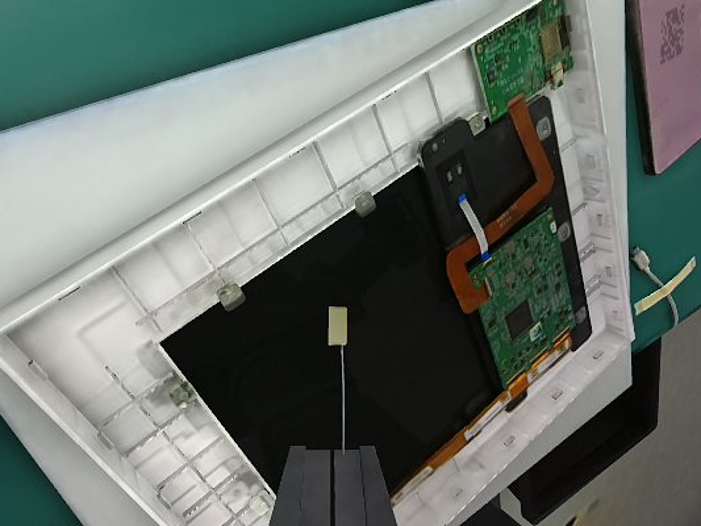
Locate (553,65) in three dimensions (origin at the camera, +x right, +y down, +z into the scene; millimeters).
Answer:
(108, -105, 276)

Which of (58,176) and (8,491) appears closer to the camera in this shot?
(58,176)

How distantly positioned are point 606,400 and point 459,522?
0.537 ft

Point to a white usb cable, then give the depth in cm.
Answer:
[642, 264], 40.3 cm

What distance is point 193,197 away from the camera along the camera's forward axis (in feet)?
0.636

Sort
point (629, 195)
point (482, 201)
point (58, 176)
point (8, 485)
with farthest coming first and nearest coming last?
point (629, 195), point (482, 201), point (8, 485), point (58, 176)

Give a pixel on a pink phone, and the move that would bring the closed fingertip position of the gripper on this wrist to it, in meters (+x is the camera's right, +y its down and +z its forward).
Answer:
(658,103), offset (0.216, -0.177, 0.202)

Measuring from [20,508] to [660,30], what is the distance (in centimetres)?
44.1

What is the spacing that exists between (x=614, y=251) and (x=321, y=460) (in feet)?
0.893

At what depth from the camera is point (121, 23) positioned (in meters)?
0.186

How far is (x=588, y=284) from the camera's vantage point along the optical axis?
0.358 meters

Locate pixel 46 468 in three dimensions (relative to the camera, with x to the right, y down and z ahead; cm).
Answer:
(-12.2, 8.3, 20.0)

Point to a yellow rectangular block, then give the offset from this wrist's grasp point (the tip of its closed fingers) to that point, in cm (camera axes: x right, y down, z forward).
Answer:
(337, 335), offset (0.1, -4.5, 0.0)

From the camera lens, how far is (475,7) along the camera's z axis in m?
0.253

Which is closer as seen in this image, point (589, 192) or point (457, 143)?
point (457, 143)

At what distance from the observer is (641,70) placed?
0.341m

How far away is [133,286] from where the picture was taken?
197mm

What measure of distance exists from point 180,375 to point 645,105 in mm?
342

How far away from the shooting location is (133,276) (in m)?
0.196

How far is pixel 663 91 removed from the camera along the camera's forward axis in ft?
1.168
